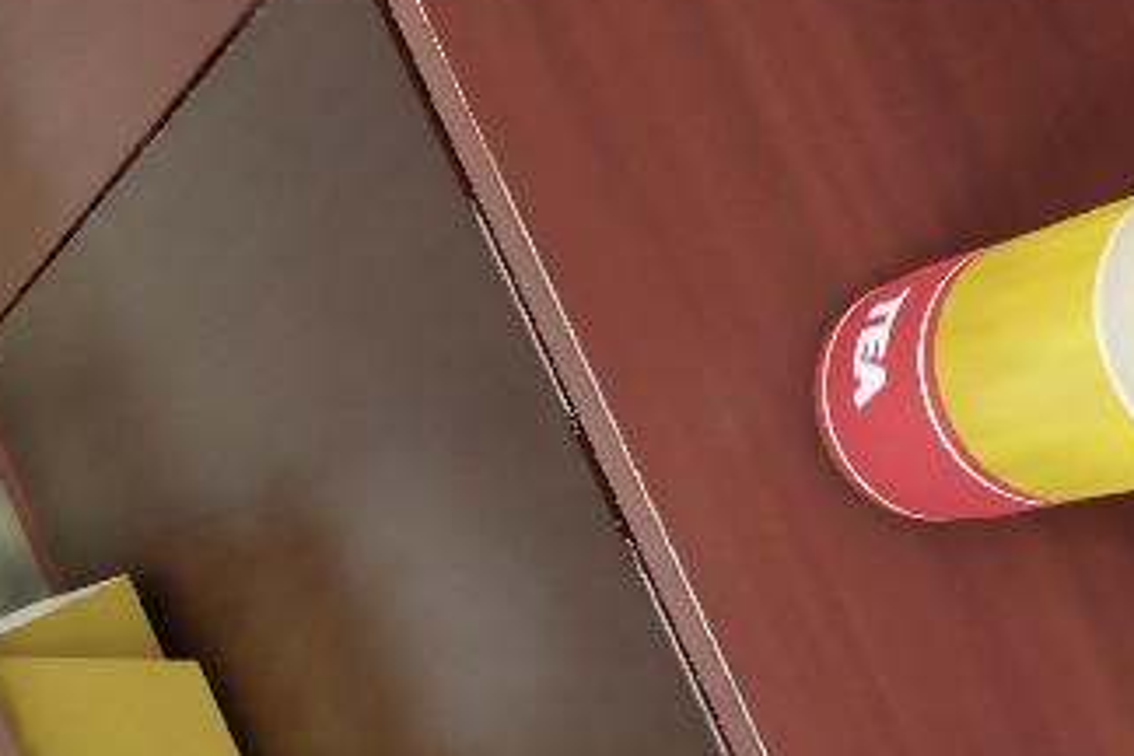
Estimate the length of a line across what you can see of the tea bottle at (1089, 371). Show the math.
Actual size ≈ 6.2 cm
Endpoints: (1044, 227), (1127, 489)
Size in the image = √((1127 − 1044)² + (489 − 227)²) = 275 px
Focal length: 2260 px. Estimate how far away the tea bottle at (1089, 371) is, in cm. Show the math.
Distance = focal length × actual size ÷ size in the image = 2260 × 6.2 ÷ 275 = 51.0 cm
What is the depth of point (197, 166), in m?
0.822
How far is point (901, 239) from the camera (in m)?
0.631
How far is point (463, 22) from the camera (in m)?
0.603
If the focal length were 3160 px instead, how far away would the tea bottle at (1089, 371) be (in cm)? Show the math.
Distance = focal length × actual size ÷ size in the image = 3160 × 6.2 ÷ 275 = 71.2 cm
